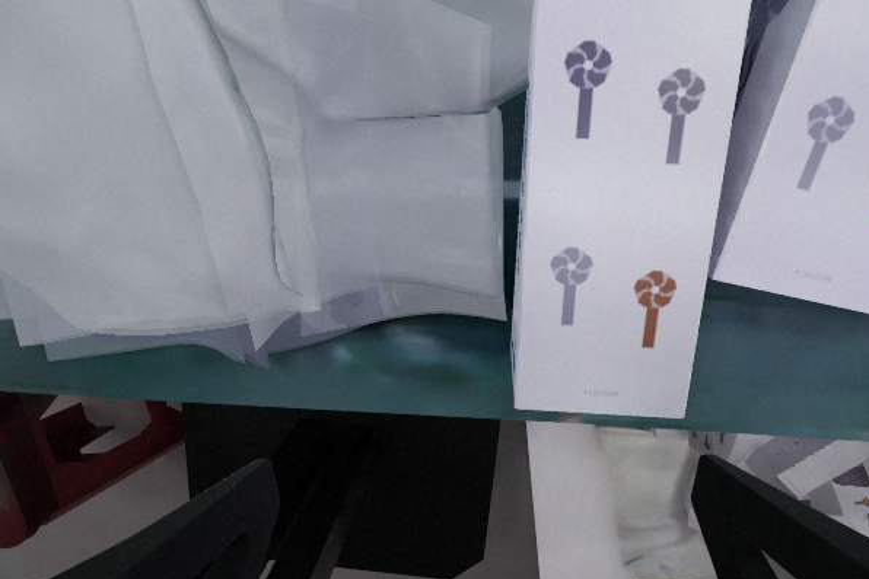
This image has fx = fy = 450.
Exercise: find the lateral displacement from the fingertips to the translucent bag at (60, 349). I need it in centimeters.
24.2 centimeters left, roughly.
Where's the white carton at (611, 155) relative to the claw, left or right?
Should be right.
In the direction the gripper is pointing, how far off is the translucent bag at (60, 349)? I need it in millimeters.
Close to 150 millimeters.
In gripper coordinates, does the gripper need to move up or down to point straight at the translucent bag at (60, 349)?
Go down.
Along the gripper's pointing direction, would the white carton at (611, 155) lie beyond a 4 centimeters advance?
yep
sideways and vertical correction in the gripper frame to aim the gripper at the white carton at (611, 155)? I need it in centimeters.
Go 4.8 centimeters right and 6.2 centimeters up.
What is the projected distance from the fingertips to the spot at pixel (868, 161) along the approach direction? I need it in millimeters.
88 millimeters.
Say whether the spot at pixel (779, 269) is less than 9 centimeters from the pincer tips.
nope
